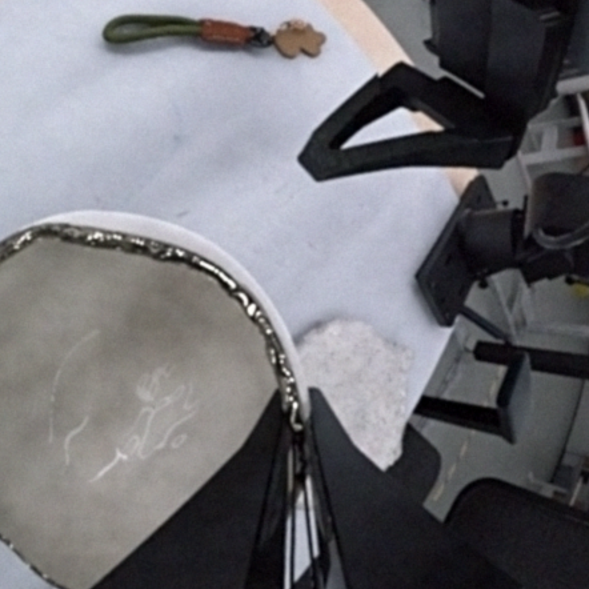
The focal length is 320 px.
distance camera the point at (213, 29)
6 inches
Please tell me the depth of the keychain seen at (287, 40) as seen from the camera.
8 inches
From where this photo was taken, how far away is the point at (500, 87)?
3 inches
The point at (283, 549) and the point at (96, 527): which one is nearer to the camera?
The point at (283, 549)
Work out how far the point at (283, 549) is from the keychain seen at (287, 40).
12 inches
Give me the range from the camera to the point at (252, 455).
2 inches
